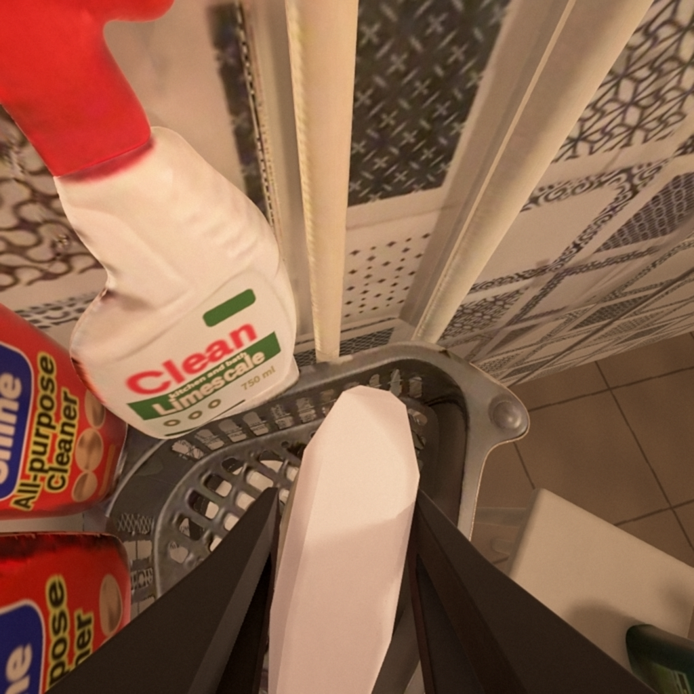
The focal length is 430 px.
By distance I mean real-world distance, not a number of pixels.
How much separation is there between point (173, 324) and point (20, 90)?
8.3cm

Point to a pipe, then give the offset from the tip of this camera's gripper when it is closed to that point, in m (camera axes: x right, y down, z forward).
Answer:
(514,166), offset (0.077, -0.123, 0.084)

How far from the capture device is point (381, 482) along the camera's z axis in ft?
0.315

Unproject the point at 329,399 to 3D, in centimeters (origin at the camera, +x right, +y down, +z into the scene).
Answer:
(-1.9, 5.4, 44.5)

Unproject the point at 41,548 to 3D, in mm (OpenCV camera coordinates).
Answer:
(-121, 80, 170)

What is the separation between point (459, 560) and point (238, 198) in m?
0.134

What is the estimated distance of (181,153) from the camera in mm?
124

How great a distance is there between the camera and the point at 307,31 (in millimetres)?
107

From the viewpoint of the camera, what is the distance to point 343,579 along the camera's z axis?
89 mm

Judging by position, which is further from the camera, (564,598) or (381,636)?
(564,598)

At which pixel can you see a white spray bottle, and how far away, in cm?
(193, 310), 16.0 cm

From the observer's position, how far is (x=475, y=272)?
28.1cm

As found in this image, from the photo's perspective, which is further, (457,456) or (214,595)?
(457,456)

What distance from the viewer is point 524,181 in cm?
20.0

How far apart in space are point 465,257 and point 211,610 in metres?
0.245

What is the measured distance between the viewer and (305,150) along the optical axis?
0.469 ft

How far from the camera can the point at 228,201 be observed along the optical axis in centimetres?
14.7

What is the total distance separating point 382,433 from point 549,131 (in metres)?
0.148

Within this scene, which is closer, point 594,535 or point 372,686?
point 372,686
